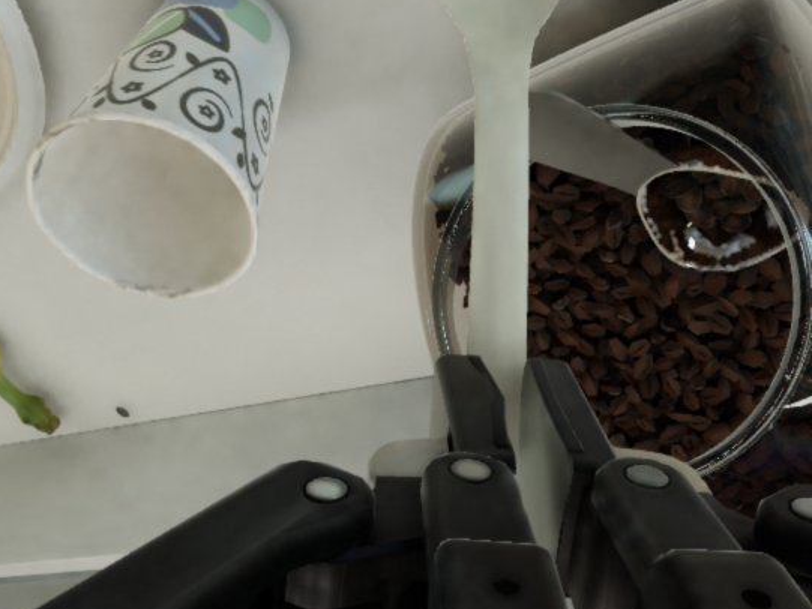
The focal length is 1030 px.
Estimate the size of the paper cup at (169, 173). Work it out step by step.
True size: about 12.8 cm
Edge pixels: (83, 269), (289, 43)
Apparent size = sqrt((289 - 83)^2 + (269 - 43)^2) = 306 px
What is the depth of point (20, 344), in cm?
64.9
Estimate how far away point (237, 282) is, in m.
0.57
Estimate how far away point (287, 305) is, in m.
0.57
